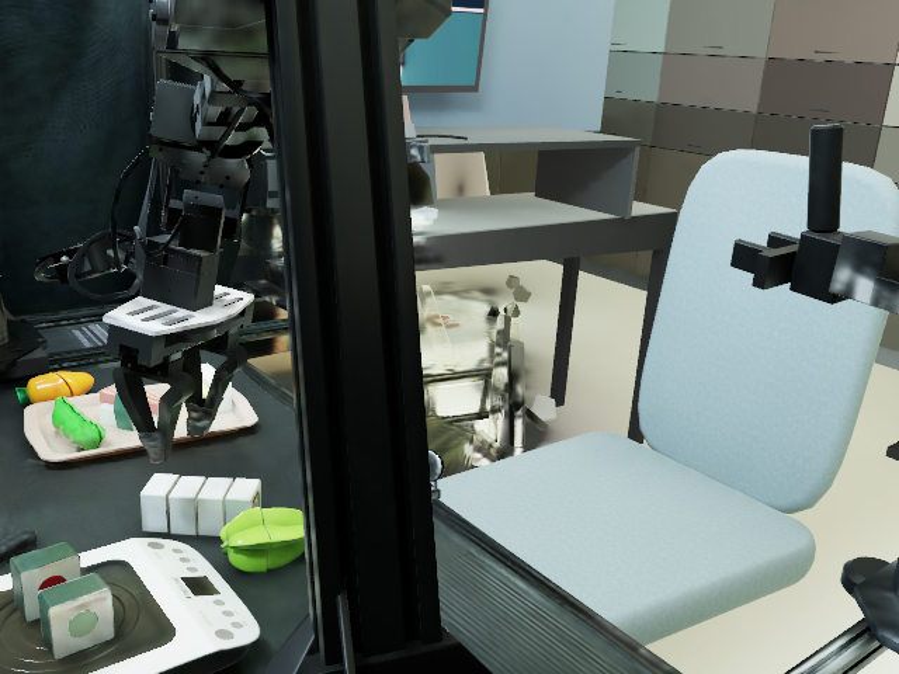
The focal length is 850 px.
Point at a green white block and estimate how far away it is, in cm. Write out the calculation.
Pixel: (80, 625)
Edges: (40, 627), (112, 604)
Apparent span = √((112 - 40)² + (627 - 604)²) = 76 px
True span ≈ 4.5 cm
Depth = focal length · true span / apparent span = 850 · 4.5 / 76 = 50.3 cm
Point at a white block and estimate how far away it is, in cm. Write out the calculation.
Pixel: (221, 489)
Edges: (207, 536), (217, 477)
Apparent span = √((217 - 207)² + (536 - 477)²) = 60 px
True span ≈ 5.0 cm
Depth = focal length · true span / apparent span = 850 · 5.0 / 60 = 70.8 cm
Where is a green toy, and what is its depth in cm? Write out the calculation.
Pixel: (288, 541)
Edges: (281, 508), (287, 562)
Apparent span = √((287 - 281)² + (562 - 508)²) = 54 px
True span ≈ 4.5 cm
Depth = focal length · true span / apparent span = 850 · 4.5 / 54 = 70.8 cm
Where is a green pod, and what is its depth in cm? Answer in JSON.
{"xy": [82, 428], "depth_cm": 84.4}
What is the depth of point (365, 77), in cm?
28.2
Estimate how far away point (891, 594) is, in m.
0.656
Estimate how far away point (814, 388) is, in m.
1.153
